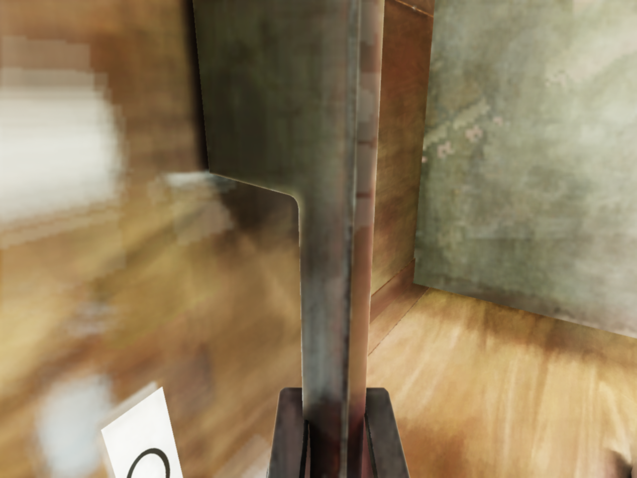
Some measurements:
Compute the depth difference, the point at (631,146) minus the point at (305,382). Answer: 54.3 cm
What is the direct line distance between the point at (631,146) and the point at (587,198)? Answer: 9.9 cm
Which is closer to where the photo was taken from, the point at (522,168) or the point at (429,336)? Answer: The point at (429,336)
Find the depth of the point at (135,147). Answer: 6.8 cm
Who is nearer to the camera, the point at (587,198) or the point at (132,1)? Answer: The point at (132,1)
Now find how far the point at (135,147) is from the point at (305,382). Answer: 5.5 cm
